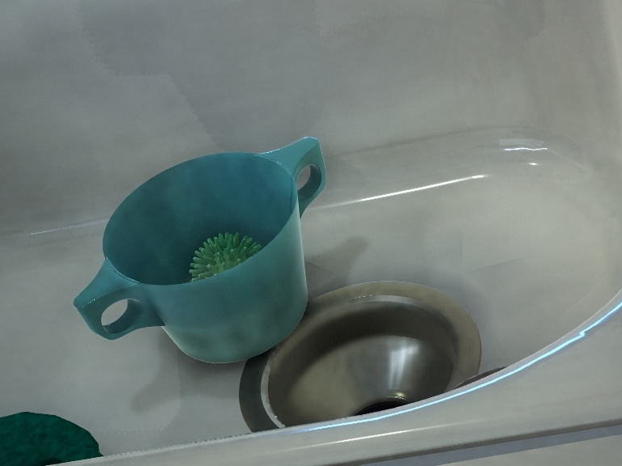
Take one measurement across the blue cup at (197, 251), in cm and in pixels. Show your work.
Real span ≈ 9.9 cm
Edge pixels: (182, 351), (212, 154)
Apparent span = sqrt((212 - 182)^2 + (351 - 154)^2) = 199 px
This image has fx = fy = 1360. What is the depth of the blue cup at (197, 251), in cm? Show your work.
Distance = focal length * real span / apparent span = 1360 * 9.9 / 199 = 67.7 cm
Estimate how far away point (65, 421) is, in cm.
59.4
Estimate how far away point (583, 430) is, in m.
0.31
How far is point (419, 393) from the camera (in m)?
0.67
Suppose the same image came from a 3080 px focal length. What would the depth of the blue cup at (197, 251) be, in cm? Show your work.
Distance = focal length * real span / apparent span = 3080 * 9.9 / 199 = 153.2 cm
